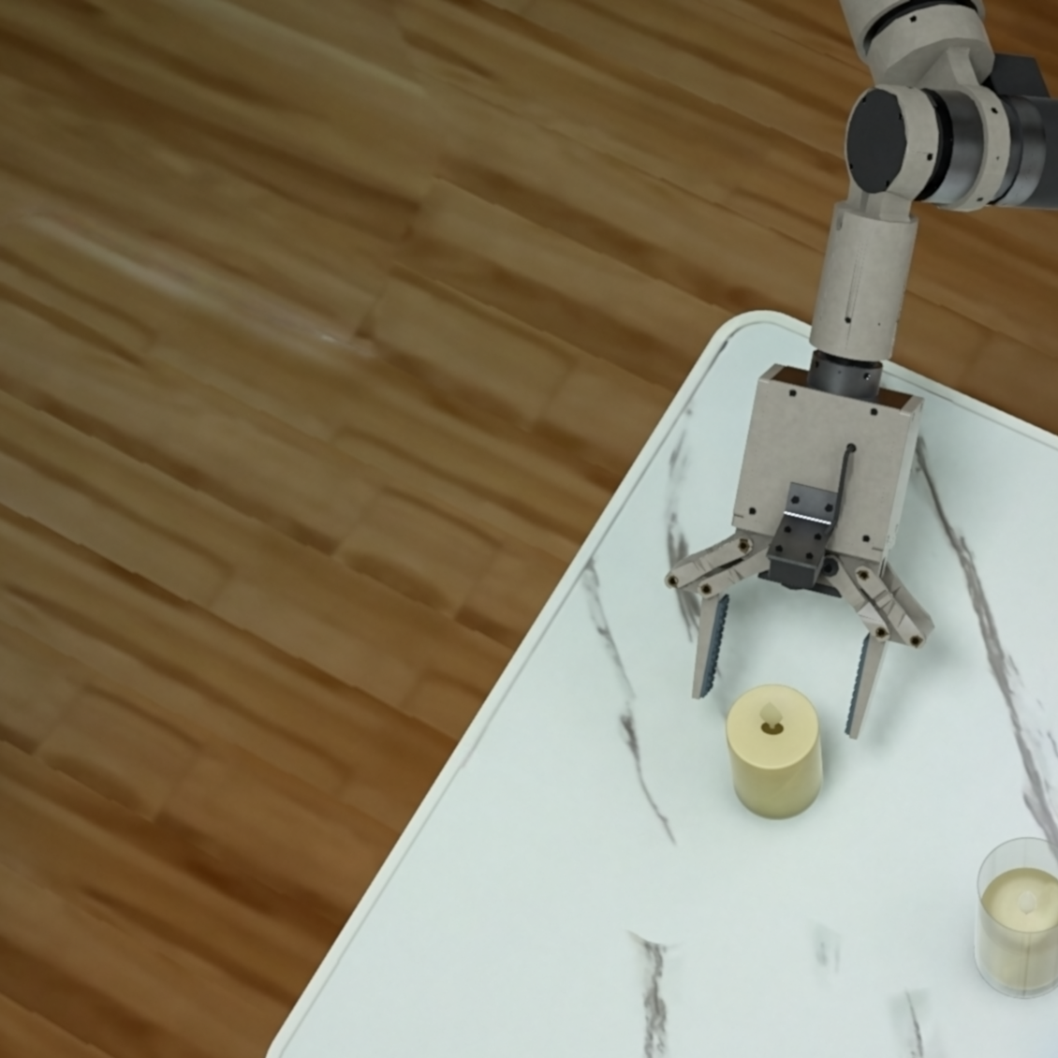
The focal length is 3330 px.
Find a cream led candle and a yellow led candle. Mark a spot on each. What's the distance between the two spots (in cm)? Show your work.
Cream led candle: at (1024, 959), depth ~ 169.2 cm
Yellow led candle: at (763, 782), depth ~ 175.5 cm
Gap in the image plane ~ 15.6 cm
Depth gap = 175.5 - 169.2 = 6.3 cm
Distance = sqrt(gap in the image plane**2 + depth gap**2) = sqrt(15.6**2 + 6.3**2) = 16.8 cm
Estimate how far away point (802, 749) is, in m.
1.741
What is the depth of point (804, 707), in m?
1.751
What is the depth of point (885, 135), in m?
1.664
